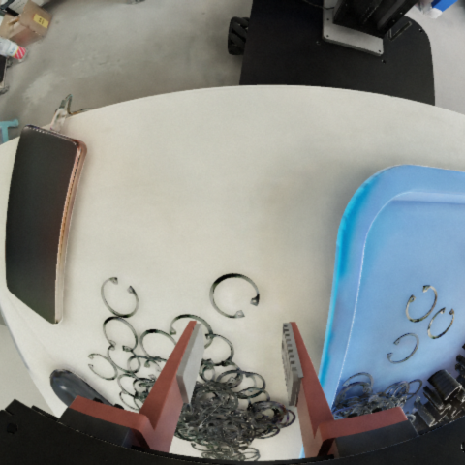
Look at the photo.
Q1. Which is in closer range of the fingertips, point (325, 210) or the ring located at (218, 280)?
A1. ring located at (218, 280)

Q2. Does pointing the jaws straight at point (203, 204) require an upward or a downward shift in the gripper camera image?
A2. up

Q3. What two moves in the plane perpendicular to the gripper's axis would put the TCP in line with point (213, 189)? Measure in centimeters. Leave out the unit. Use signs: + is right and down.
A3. [-2.0, -7.5]

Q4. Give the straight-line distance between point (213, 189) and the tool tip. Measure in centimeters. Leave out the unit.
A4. 9.1

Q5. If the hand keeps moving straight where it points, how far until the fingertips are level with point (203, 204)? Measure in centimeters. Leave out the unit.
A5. 4.8

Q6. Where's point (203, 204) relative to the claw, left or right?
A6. left

